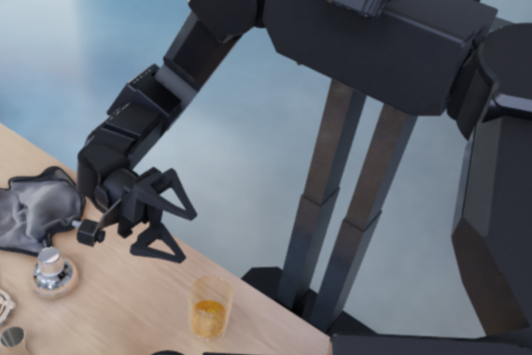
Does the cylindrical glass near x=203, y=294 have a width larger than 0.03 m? Yes.
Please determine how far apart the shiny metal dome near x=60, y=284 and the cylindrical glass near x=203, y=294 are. 0.265 m.
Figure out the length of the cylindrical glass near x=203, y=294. 0.122 m.
